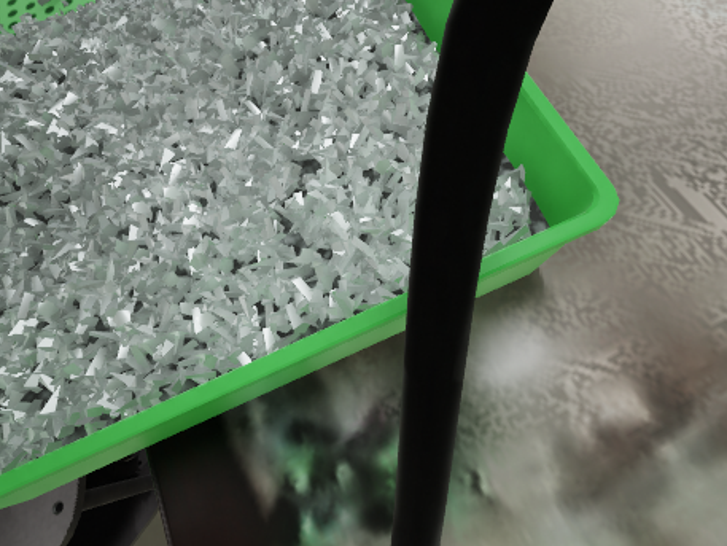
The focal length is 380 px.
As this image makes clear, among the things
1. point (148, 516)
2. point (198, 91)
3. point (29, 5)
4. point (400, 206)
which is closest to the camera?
point (400, 206)

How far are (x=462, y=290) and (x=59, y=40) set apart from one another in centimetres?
14.6

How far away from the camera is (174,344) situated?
8.4 centimetres

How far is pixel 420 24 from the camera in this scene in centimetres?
10.1

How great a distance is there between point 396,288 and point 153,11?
0.12 m

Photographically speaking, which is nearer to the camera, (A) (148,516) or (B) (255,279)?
(B) (255,279)

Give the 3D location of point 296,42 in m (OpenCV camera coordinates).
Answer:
(-0.017, -0.061, 0.100)

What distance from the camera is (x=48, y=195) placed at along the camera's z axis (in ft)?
0.35

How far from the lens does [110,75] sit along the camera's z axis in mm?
106

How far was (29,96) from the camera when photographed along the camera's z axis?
0.365 feet

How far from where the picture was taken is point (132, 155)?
0.319 ft

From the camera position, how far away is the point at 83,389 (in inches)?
3.30

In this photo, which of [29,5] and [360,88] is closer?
[360,88]

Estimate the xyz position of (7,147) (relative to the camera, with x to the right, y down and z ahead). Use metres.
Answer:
(-0.095, -0.034, 0.105)

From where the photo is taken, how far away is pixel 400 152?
84mm

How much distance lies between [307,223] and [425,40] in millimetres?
60

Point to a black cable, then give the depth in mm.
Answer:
(457, 142), 30 mm

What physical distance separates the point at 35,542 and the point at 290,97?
1.765 ft
